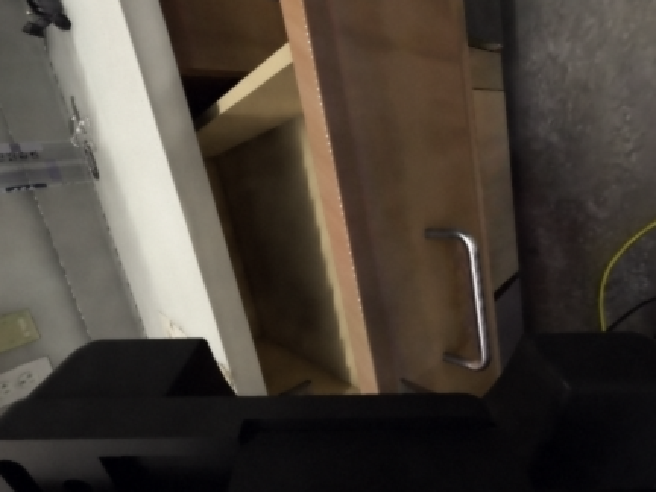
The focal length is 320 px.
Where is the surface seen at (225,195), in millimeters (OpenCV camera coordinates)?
(-187, -96, 608)

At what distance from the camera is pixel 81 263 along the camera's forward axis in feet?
2.448

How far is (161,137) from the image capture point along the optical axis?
0.902ft

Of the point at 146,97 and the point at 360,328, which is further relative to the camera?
the point at 146,97

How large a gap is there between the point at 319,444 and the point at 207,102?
0.696 m

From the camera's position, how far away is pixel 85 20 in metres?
0.354

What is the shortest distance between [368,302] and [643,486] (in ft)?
0.486

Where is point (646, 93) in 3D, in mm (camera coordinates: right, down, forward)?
(658, -313, 612)

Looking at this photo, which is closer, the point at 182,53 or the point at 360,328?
the point at 360,328

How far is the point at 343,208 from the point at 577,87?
0.839 m

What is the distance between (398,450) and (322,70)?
6.86 inches

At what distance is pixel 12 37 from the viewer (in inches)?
26.24

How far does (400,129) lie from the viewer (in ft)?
0.675

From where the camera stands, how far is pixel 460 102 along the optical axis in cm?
25.2

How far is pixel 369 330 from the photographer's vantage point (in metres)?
0.194

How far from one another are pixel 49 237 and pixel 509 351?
1.099 metres

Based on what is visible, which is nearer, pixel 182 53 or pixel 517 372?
pixel 517 372

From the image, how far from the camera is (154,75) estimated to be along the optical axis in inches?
10.62

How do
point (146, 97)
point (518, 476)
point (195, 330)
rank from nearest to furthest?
point (518, 476) < point (146, 97) < point (195, 330)

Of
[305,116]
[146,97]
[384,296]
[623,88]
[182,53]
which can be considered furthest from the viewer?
[623,88]

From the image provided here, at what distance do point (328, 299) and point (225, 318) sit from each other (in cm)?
16.2

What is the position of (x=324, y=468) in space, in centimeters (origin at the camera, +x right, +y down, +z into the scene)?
(0.0, 2.2, 3.2)

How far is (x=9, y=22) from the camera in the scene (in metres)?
0.663
